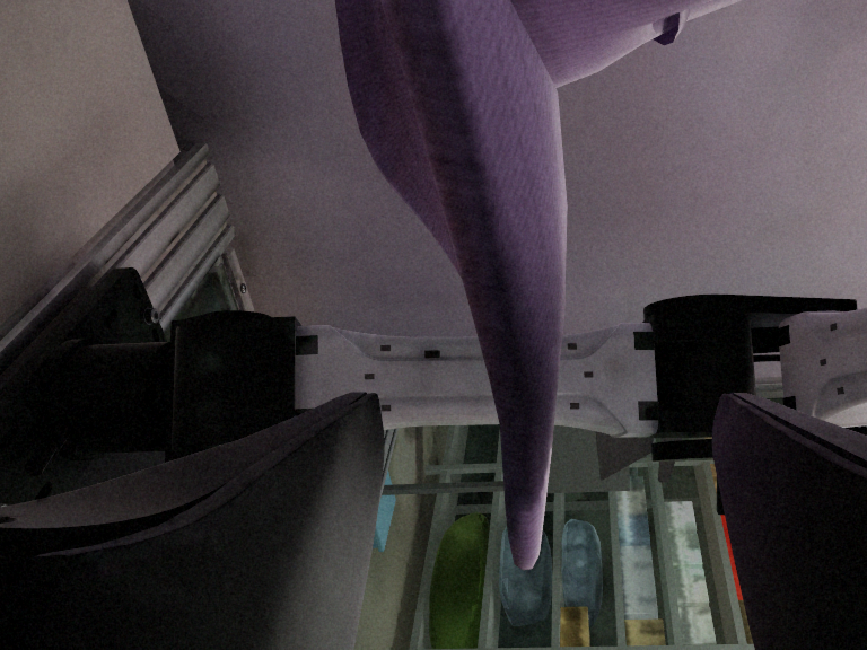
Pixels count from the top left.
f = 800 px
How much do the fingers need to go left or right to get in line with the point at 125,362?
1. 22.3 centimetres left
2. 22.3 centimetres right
1.
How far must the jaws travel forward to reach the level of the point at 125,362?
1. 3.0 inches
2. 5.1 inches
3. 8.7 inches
3.
